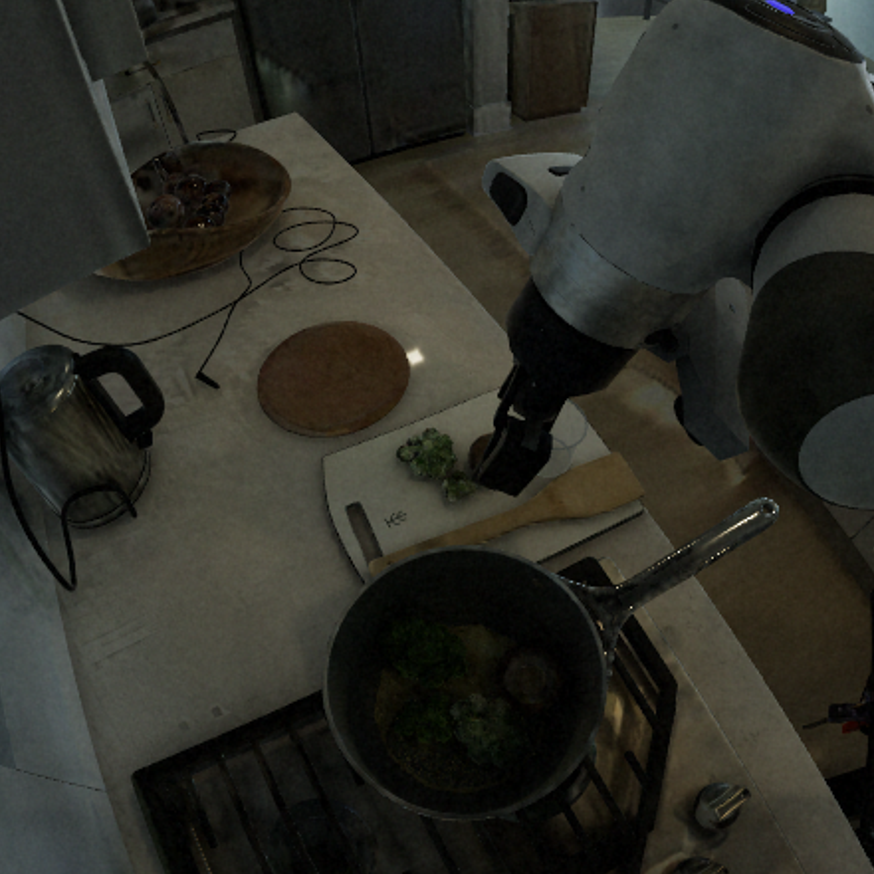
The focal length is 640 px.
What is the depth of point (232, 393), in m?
0.771
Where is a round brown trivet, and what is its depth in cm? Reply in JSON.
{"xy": [351, 371], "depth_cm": 76.8}
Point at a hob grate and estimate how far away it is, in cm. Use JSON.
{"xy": [157, 807], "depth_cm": 49.1}
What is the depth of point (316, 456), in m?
0.714
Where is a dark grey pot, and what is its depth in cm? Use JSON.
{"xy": [397, 589], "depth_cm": 50.0}
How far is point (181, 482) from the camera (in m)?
0.711
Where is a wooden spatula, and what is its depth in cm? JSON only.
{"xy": [569, 494], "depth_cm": 64.9}
